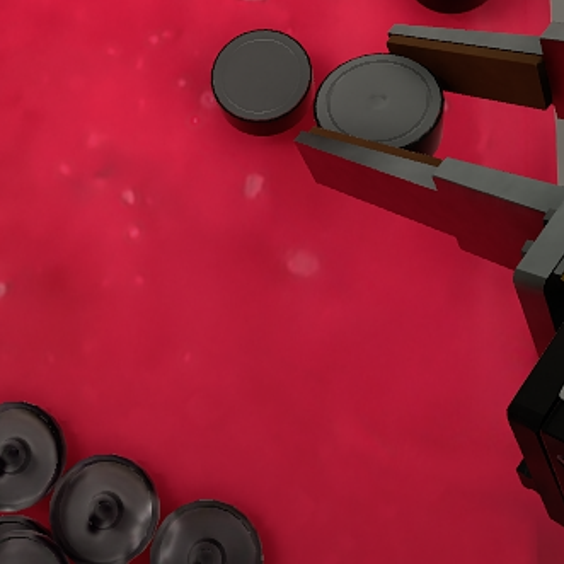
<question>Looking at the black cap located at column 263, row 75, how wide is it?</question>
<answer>Maybe 3.4 centimetres.</answer>
